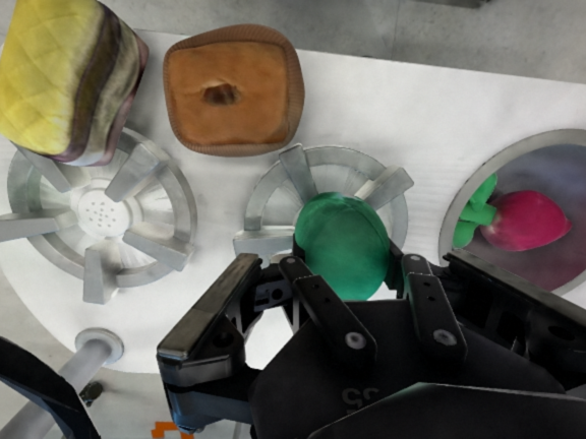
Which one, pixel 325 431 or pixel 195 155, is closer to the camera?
pixel 325 431

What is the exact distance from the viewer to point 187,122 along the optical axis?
13.1 centimetres

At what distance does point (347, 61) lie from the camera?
168 mm

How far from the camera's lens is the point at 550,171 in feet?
0.751

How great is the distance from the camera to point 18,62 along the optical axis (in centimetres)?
12.1

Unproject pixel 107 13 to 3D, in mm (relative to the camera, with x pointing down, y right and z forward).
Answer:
(-104, -93, 129)

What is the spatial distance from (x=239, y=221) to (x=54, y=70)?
13.1 cm

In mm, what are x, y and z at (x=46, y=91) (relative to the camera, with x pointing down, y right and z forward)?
(-61, -117, 123)

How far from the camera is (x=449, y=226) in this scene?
0.206m

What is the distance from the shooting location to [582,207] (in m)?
0.227

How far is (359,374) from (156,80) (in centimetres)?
20.4

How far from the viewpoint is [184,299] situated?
0.232 metres

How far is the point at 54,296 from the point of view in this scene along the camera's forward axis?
9.08 inches

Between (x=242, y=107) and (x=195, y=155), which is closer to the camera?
(x=242, y=107)

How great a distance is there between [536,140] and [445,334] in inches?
7.97

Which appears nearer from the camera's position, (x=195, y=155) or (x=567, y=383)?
(x=567, y=383)
